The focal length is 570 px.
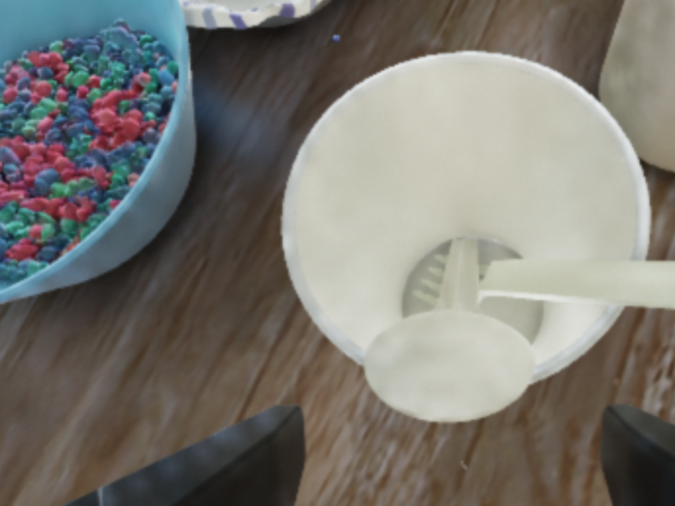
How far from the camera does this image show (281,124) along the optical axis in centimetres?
29.1

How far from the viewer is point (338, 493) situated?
0.762ft

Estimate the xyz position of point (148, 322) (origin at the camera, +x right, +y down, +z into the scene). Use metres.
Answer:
(-0.082, 0.031, 0.276)

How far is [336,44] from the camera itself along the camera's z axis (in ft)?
0.98

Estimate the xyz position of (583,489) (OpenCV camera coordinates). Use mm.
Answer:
(96, 93, 208)

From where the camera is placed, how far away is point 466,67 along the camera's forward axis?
5.88 inches

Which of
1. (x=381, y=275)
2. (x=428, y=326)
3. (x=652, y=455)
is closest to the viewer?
(x=652, y=455)

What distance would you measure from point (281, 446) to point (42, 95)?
271 mm

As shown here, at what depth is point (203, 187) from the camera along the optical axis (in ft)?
0.95

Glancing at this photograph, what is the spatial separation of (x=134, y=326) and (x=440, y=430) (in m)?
0.14

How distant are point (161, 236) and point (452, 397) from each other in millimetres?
211

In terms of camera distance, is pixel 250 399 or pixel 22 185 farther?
pixel 22 185

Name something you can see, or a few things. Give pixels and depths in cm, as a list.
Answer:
- blue bowl (77, 124): 28.5 cm
- cream spoon (458, 359): 11.1 cm
- cream fork (568, 285): 13.1 cm

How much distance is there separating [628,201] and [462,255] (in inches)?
3.43

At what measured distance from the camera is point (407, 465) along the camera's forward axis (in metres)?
0.23

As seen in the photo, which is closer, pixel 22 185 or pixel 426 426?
pixel 426 426

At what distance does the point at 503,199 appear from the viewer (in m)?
0.21

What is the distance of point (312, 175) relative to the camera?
0.504 ft
